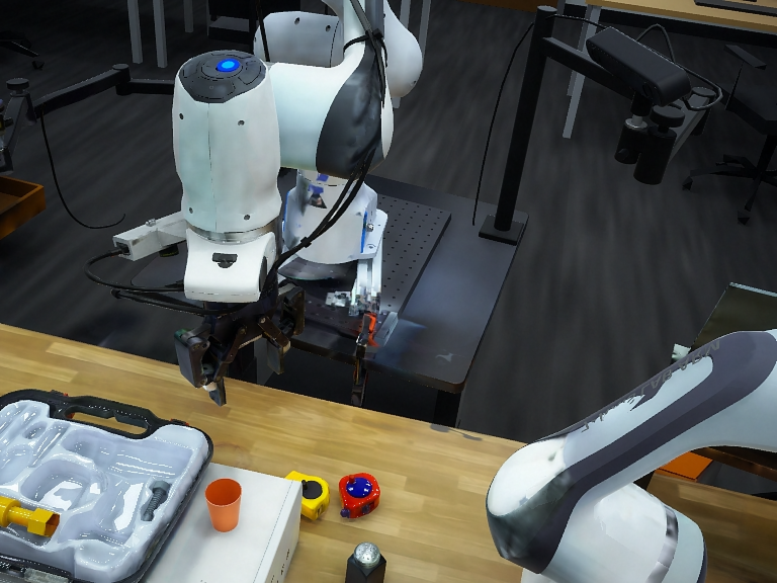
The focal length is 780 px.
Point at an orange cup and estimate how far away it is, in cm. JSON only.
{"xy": [222, 498], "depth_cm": 89.2}
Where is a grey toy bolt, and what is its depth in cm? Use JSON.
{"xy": [160, 485], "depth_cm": 85.3}
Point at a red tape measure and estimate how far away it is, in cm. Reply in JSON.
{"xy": [360, 498], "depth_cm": 104.8}
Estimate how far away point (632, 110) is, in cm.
88.5
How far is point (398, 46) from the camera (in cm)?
112.1
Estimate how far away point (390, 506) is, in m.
1.076
